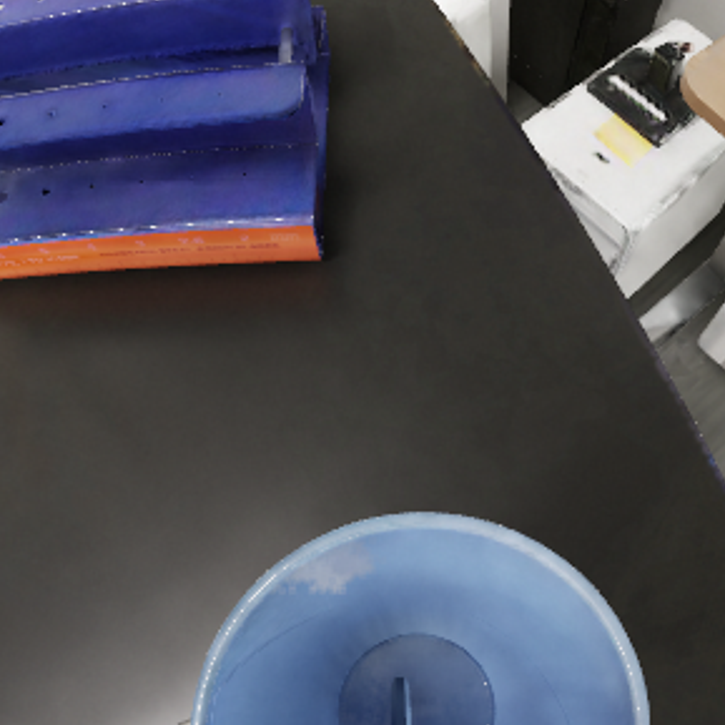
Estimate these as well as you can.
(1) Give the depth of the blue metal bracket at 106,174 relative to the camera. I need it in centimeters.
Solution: around 32.0 centimeters
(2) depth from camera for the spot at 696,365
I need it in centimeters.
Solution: around 132.7 centimeters
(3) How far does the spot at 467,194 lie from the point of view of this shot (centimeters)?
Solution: around 34.5 centimeters
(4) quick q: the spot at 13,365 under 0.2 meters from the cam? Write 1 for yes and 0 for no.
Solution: 0
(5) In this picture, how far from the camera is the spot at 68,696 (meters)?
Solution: around 0.275 meters
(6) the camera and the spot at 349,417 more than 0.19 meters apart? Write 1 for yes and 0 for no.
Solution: 1
